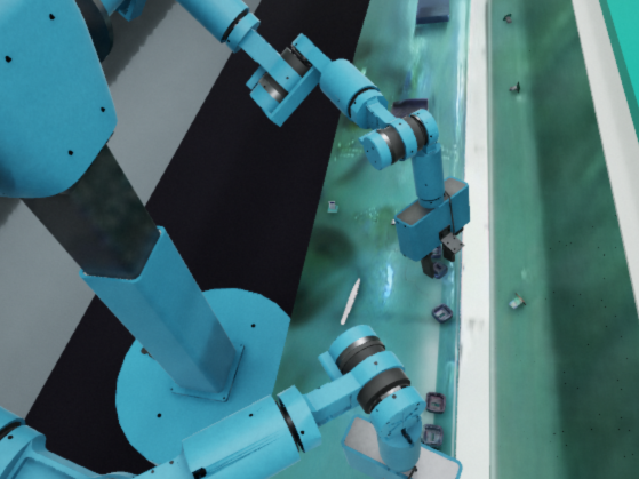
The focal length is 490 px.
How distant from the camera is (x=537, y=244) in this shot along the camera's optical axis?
0.984m

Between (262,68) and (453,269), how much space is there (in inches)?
21.06

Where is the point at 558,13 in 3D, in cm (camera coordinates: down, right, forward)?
(-68.7, 72.4, 150.6)

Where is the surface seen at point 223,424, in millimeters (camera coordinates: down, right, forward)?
(174, -90, 452)

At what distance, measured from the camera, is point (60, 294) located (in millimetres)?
2035

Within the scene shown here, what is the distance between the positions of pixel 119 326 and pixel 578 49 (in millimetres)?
1809

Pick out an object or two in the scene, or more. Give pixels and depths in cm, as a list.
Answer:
- white rail (474, 168): 112.9 cm
- dark blue-grey block (439, 10): 156.9 cm

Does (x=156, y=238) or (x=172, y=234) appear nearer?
(x=156, y=238)

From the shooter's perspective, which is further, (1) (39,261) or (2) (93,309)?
(1) (39,261)

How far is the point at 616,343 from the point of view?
0.835 metres

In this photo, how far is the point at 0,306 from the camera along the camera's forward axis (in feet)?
6.684

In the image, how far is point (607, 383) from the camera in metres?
0.795

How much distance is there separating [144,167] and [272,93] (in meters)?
1.805

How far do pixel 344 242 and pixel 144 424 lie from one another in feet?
2.557

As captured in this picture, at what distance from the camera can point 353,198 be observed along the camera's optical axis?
112.9 centimetres

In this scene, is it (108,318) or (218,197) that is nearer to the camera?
(108,318)

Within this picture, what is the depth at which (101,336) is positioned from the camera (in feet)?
6.116

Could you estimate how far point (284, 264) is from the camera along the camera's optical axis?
1.964 m
